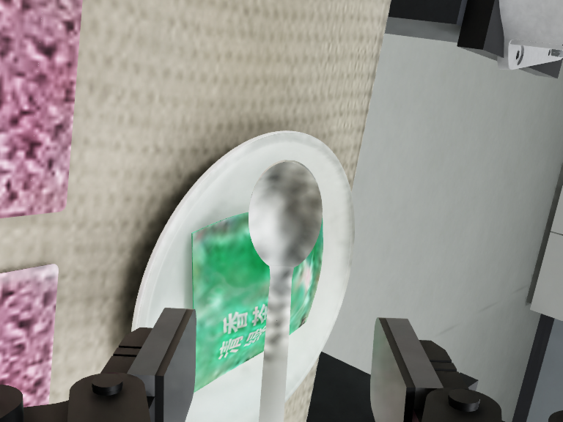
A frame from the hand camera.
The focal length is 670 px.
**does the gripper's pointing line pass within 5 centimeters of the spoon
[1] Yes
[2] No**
[1]

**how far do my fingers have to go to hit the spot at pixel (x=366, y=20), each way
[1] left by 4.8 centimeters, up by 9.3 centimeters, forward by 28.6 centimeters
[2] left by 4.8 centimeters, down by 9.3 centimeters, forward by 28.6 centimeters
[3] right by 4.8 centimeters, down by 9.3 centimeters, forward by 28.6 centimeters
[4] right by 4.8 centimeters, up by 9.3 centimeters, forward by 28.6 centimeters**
[4]

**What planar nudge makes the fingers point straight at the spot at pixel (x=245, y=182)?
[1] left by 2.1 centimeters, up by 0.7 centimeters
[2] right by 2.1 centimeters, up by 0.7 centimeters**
[1]

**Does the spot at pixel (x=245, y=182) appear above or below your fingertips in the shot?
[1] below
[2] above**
[2]

